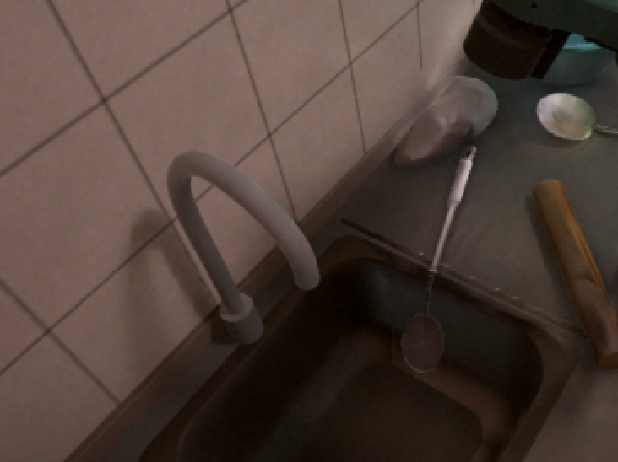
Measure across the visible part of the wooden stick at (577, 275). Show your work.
Physical size ≈ 4.1 cm
Edge pixels: (564, 281), (597, 268)
Apparent size = sqrt((597 - 564)^2 + (281 - 268)^2) = 35 px
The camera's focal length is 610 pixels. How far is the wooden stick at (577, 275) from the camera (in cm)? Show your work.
Distance from the camera = focal length * physical size / apparent size = 610 * 4.1 / 35 = 71.5 cm
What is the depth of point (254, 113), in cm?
68.3
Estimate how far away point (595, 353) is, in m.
0.67
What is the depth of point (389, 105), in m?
0.91
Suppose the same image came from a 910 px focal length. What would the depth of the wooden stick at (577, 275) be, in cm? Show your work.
Distance from the camera = focal length * physical size / apparent size = 910 * 4.1 / 35 = 106.6 cm
